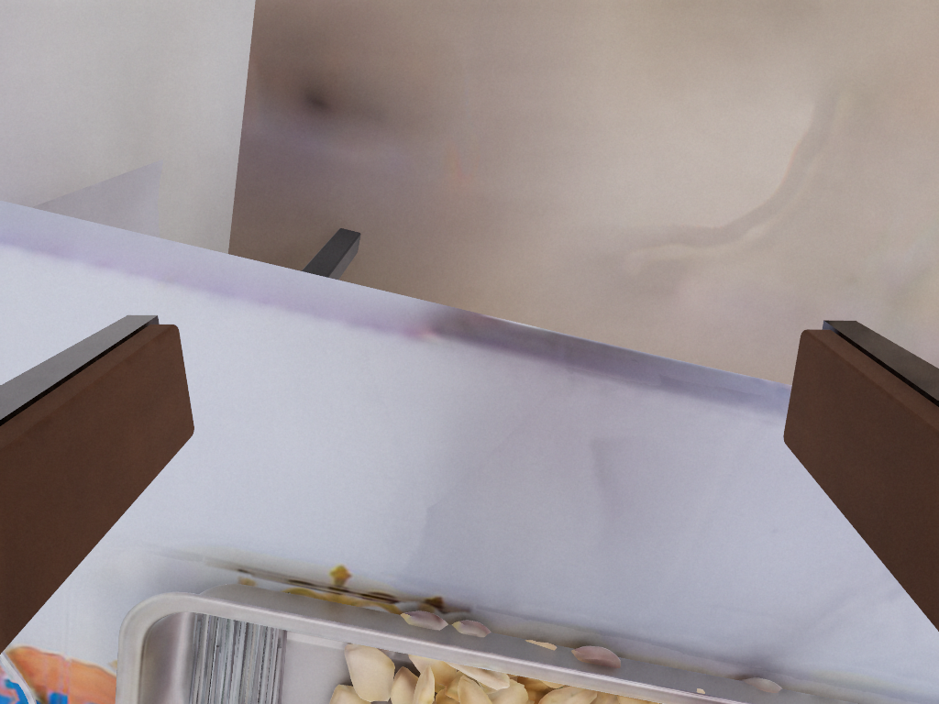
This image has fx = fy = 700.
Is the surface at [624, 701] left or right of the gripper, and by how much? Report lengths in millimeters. Right by 78 millimeters
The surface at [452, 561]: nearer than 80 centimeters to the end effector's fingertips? Yes
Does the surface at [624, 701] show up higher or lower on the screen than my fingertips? Lower
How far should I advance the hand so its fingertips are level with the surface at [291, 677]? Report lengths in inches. Approximately 10.4 inches
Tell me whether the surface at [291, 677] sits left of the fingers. Yes
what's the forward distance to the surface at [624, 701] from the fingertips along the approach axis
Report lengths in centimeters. Approximately 22.5 centimeters
